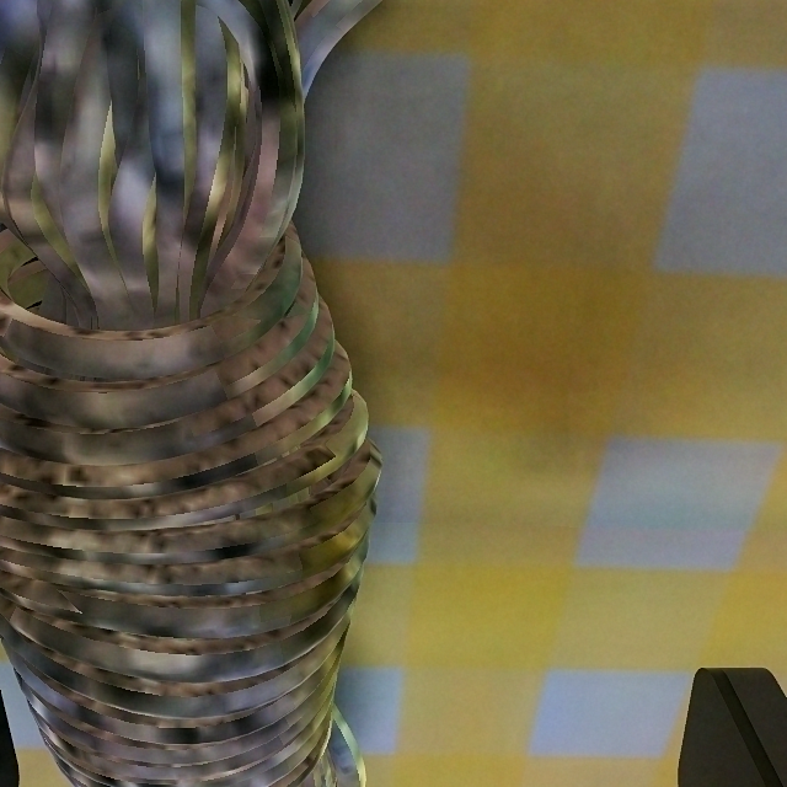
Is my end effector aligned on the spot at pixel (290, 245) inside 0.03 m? no
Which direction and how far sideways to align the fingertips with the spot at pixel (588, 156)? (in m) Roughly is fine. right 0.03 m
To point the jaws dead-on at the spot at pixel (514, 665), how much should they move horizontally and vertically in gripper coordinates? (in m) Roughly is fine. right 0.03 m, down 0.04 m
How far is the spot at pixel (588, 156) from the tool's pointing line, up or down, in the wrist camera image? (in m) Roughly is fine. up 0.06 m
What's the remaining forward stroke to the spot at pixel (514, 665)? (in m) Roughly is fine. around 0.05 m
